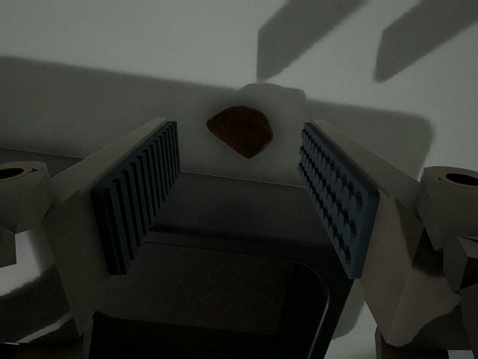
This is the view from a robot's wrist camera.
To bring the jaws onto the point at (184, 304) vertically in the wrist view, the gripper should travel 5 inches down.
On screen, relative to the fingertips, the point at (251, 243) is lower.
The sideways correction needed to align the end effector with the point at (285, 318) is 1 inch right.
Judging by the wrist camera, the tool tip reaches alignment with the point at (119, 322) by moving down.
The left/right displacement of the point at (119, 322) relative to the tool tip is 3 inches left.
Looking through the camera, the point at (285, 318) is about 7 inches away.
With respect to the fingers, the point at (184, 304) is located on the left.
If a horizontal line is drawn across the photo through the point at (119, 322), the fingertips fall above it.
